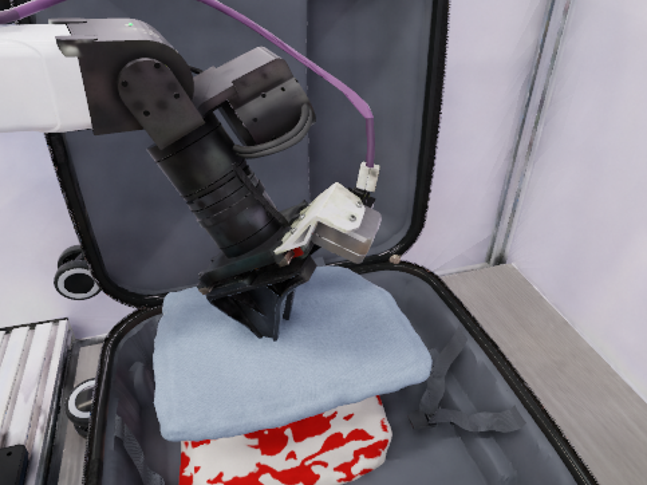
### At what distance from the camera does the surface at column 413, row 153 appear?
around 24.8 inches

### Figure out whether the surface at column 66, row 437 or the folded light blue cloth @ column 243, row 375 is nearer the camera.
the folded light blue cloth @ column 243, row 375

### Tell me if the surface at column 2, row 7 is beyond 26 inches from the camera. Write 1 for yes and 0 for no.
0

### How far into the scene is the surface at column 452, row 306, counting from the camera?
around 24.4 inches

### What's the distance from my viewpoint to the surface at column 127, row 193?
around 21.7 inches

